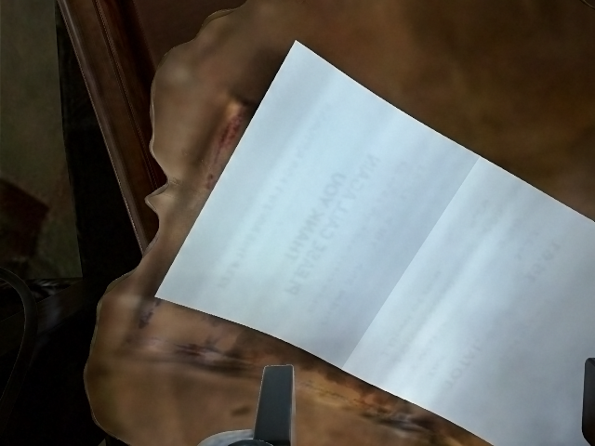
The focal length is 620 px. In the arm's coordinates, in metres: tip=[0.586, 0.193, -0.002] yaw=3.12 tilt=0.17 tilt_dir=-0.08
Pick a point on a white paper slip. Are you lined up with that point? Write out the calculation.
White paper slip: at (461, 258)
Going straight down, the gripper lands at: (427, 336)
Gap right in the picture ≈ 0.010 m
Gap up in the picture ≈ 0.025 m
Picture right, in the arm's axes = (cos(yaw), sin(yaw)) = (cos(3.12), sin(3.12)) = (-1.000, 0.022)
Picture up, in the arm's axes = (-sin(yaw), cos(yaw)) = (-0.022, -1.000)
Move = gap right × picture right + gap up × picture up = 0.010 × (-1.000, 0.022) + 0.025 × (-0.022, -1.000) = (-0.011, -0.025) m
Target = tip + move = (0.586, 0.193) + (-0.011, -0.025) = (0.575, 0.168) m
Length of the move = √((-0.011)² + (-0.025)²) = 0.027 m
Lined up (within 0.02 m)? 0.027 ≥ 0.02, so no
